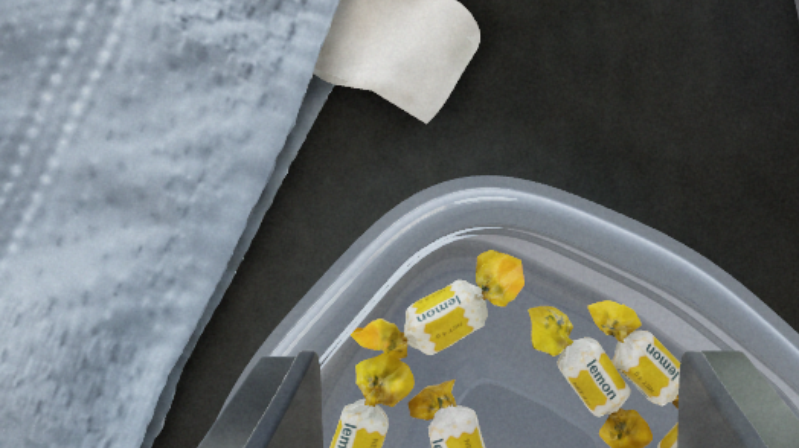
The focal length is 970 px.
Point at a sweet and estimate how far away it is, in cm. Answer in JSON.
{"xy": [584, 364], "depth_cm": 30.0}
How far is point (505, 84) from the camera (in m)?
0.307
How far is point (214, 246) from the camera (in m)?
0.286
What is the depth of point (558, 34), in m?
0.309
